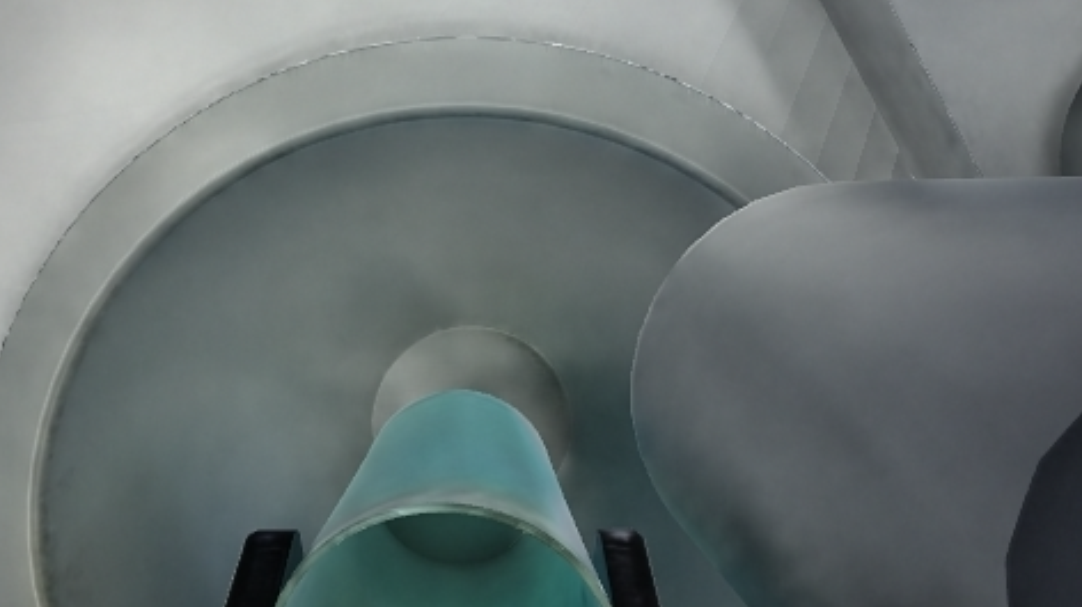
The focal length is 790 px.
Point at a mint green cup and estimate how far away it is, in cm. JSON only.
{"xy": [461, 605], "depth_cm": 15.4}
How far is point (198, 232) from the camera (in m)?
0.14
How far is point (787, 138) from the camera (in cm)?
12.5
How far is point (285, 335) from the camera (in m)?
0.18
